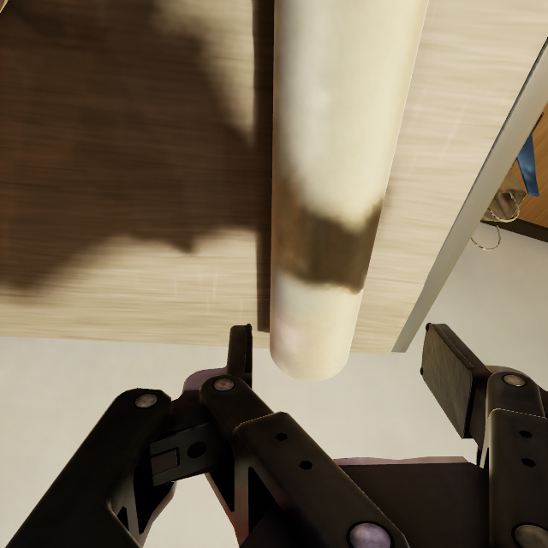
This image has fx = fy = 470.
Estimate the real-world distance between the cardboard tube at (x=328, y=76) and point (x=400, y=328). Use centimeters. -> 19.4 centimeters
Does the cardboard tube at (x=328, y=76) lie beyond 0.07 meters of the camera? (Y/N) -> Y
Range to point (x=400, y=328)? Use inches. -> 11.6 inches
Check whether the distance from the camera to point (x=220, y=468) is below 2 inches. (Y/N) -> N
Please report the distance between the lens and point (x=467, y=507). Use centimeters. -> 8.4 centimeters
